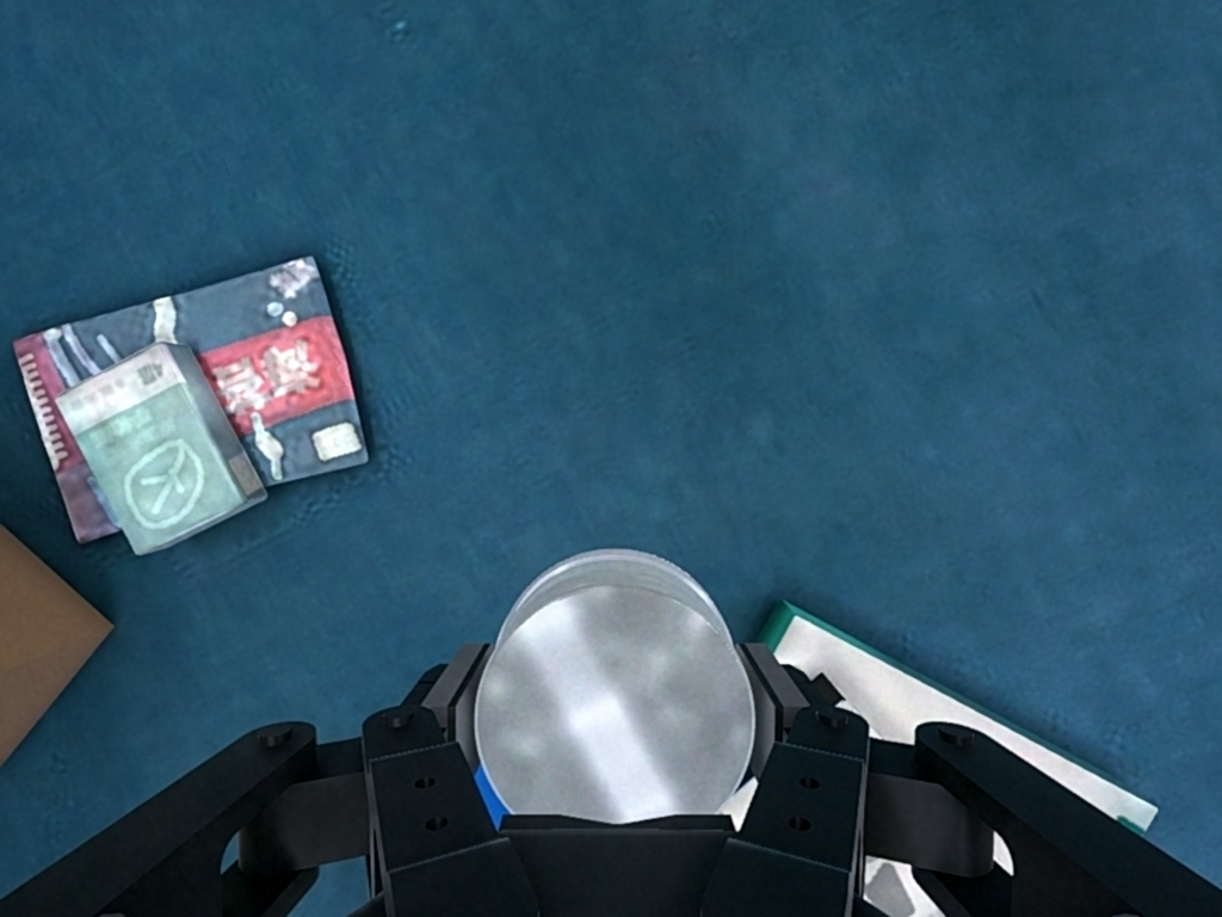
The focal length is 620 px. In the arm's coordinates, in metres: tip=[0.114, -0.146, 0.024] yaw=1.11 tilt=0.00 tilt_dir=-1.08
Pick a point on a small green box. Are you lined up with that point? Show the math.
Small green box: at (197, 479)
Where the gripper would land: (614, 671)
Gap right in the picture ≈ -0.179 m
Gap up in the picture ≈ 0.041 m
Picture right, in the arm's axes = (cos(yaw), sin(yaw)) = (cos(1.11), sin(1.11)) = (0.445, 0.896)
Picture up, in the arm's axes = (-sin(yaw), cos(yaw)) = (-0.896, 0.445)
Move = gap right × picture right + gap up × picture up = -0.179 × (0.445, 0.896) + 0.041 × (-0.896, 0.445) = (-0.116, -0.142) m
Goal = tip + move = (0.114, -0.146) + (-0.116, -0.142) = (-0.002, -0.288) m
Length of the move = √((-0.116)² + (-0.142)²) = 0.183 m
Lined up (within 0.02 m)? 0.183 ≥ 0.02, so no
